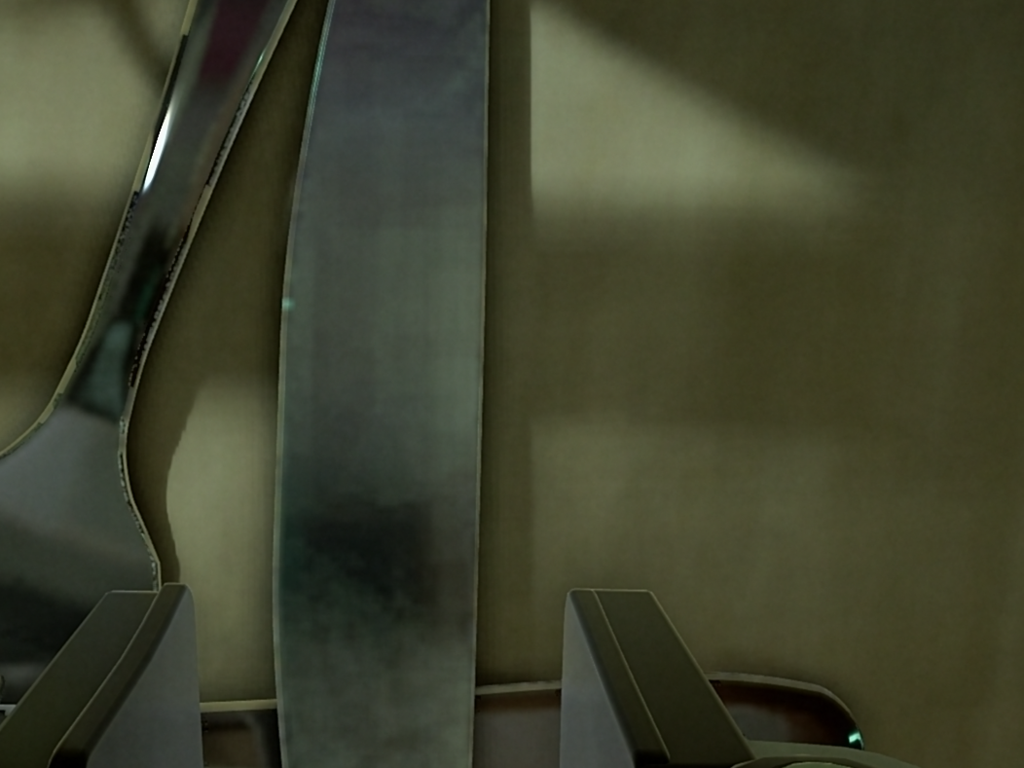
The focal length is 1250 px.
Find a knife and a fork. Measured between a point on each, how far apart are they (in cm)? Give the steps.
Knife: pixel (397, 667), depth ≈ 13.2 cm
Fork: pixel (73, 521), depth ≈ 13.4 cm
Offset in the image plane ≈ 3.8 cm
Depth offset = 13.4 − 13.2 = 0.2 cm
Distance = √(offset in the image plane² + depth offset²) = √(3.8² + 0.2²) = 3.8 cm
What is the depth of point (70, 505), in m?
0.133
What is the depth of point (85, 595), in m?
0.137
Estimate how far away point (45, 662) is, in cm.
13.8
